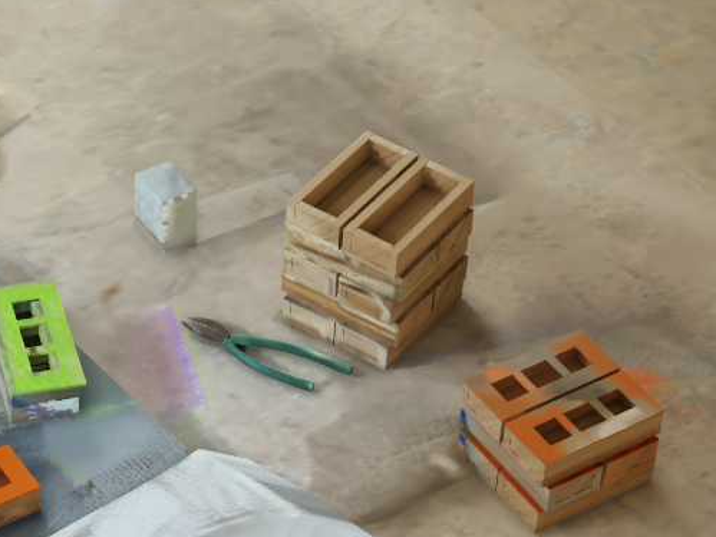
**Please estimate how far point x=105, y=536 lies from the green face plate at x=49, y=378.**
About 0.23 m

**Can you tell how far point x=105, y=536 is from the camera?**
About 3.23 m

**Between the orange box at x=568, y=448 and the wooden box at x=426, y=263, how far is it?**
About 0.34 m

